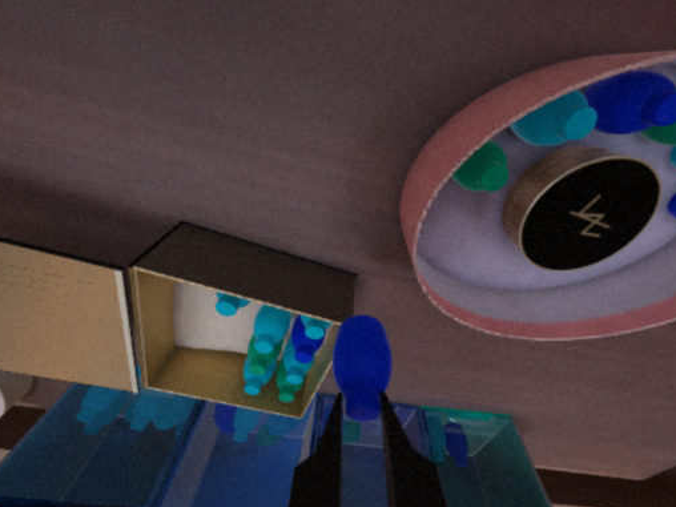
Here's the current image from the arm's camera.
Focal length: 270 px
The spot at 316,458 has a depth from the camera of 7.8 centimetres.
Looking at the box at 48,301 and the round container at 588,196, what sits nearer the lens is the round container.
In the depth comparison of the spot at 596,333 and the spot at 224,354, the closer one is the spot at 596,333.
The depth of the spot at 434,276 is 19.5 centimetres.
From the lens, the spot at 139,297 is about 16.9 centimetres away.
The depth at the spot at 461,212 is 17.9 centimetres.
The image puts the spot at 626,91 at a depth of 11.4 centimetres.
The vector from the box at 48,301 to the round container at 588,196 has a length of 30.9 centimetres.
